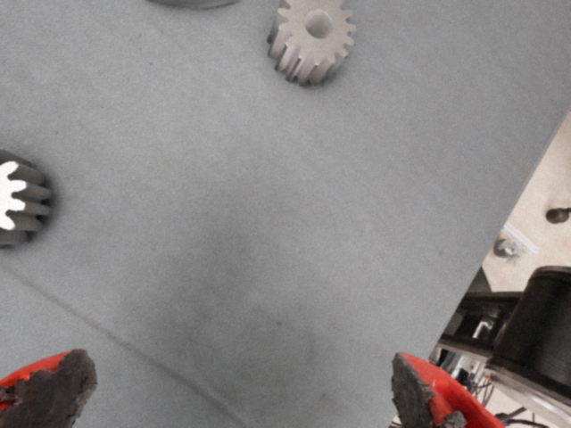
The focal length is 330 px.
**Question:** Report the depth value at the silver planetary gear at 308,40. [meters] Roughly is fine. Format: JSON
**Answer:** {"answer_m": 0.16}

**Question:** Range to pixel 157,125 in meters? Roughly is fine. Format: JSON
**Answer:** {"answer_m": 0.17}

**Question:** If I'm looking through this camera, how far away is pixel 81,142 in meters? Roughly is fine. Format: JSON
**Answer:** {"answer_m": 0.16}

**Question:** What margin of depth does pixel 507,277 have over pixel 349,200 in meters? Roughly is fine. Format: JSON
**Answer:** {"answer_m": 1.14}

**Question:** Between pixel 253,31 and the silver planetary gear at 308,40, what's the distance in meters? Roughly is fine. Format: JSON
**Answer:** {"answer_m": 0.04}

